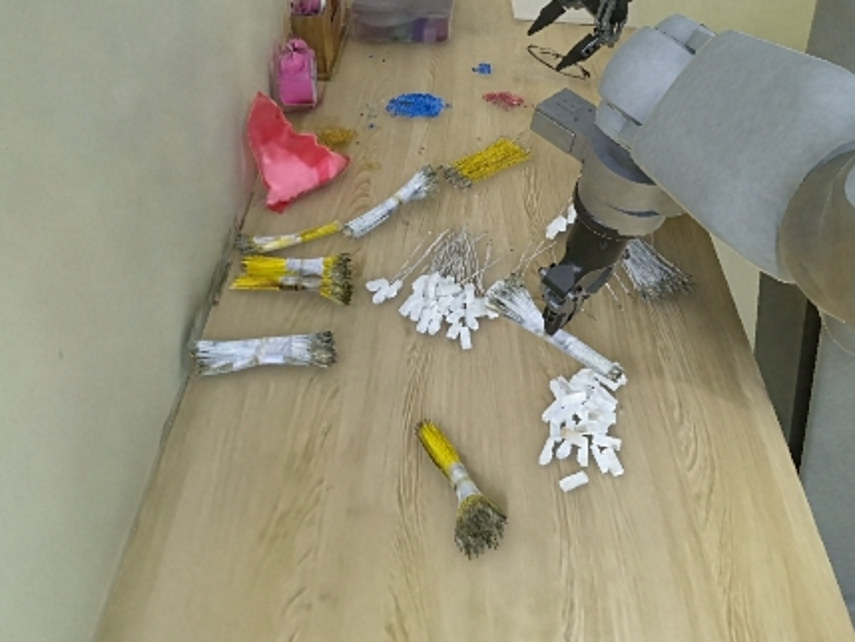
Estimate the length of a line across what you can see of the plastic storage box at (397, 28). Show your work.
Actual size: about 17.3 cm
Edge pixels: (353, 28), (449, 28)
Apparent size = 449 - 353 = 96 px
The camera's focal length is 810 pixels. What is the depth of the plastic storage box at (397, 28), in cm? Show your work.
Depth = focal length * actual size / apparent size = 810 * 17.3 / 96 = 146.0 cm
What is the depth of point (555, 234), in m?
1.030
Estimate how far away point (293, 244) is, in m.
1.018
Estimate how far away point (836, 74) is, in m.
0.364
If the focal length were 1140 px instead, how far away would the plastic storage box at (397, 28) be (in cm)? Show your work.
Depth = focal length * actual size / apparent size = 1140 * 17.3 / 96 = 205.4 cm
